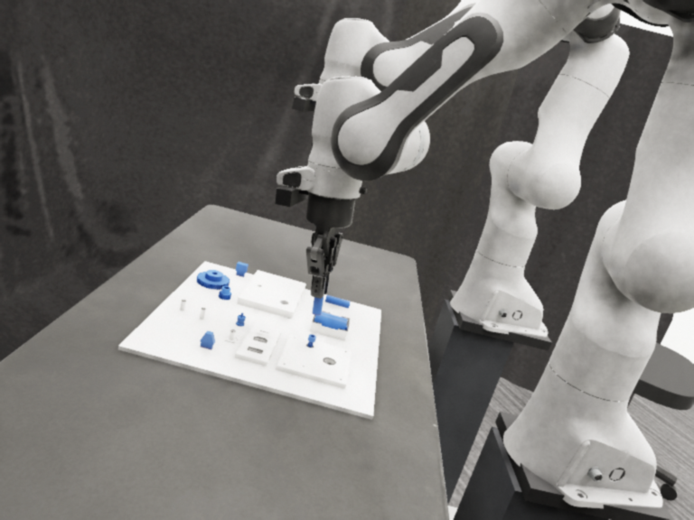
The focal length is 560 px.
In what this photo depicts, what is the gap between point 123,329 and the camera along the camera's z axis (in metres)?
0.869

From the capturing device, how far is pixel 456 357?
1251mm

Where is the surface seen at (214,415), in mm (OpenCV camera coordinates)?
(-173, 204, 735)

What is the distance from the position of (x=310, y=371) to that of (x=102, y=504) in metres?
0.363

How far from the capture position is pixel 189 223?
138.5 cm

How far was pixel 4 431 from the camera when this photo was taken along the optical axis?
2.036ft

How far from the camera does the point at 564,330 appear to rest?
76.0 centimetres

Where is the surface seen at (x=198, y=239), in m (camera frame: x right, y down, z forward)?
(-0.344, -0.047, 1.299)

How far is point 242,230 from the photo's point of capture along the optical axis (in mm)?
1436

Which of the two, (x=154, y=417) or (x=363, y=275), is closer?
(x=154, y=417)

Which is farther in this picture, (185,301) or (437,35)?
(437,35)

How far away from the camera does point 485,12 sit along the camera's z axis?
67.2 centimetres

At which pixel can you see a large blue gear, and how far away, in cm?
(206,280), 106.9 cm

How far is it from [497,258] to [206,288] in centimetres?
60.3

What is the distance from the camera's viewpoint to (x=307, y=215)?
2.916 ft

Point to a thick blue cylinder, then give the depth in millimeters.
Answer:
(325,322), 1002 millimeters

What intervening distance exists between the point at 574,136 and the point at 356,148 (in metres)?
0.582

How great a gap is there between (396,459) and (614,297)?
0.359 metres

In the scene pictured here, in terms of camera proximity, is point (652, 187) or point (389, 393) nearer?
point (652, 187)
